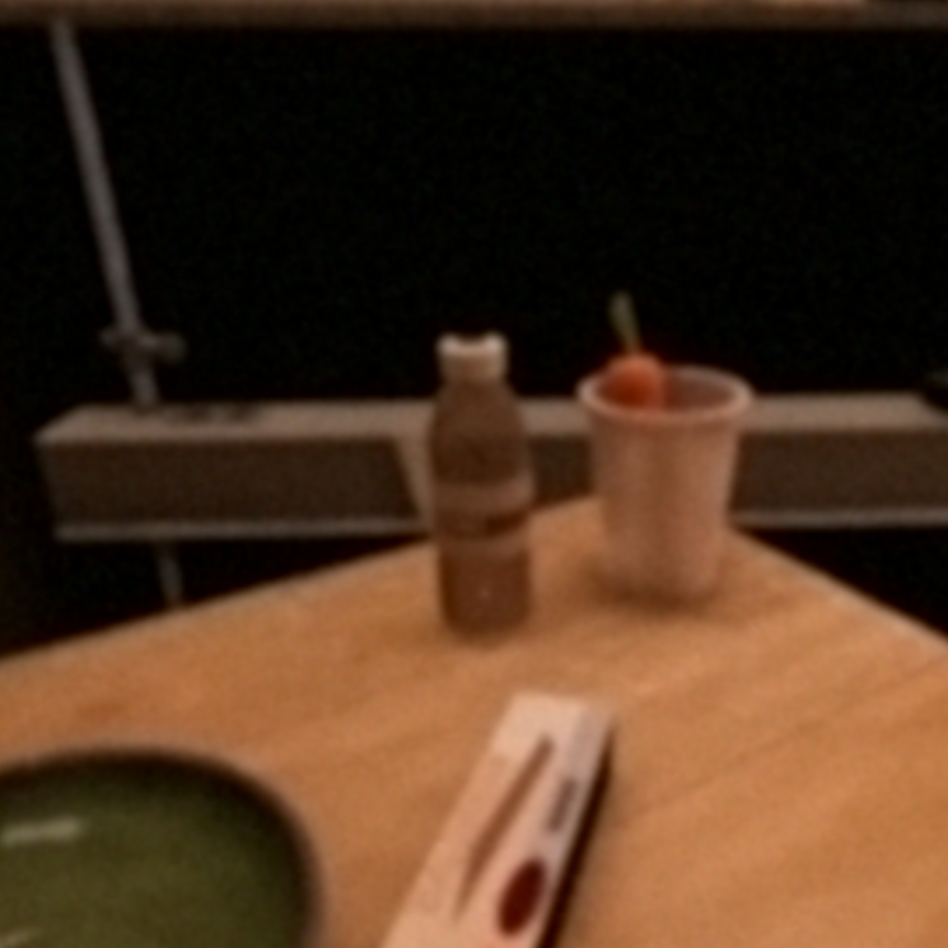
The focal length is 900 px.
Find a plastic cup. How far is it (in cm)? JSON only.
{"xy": [662, 460], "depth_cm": 52.1}
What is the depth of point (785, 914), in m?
0.35
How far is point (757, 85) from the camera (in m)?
0.96
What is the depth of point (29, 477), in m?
1.17
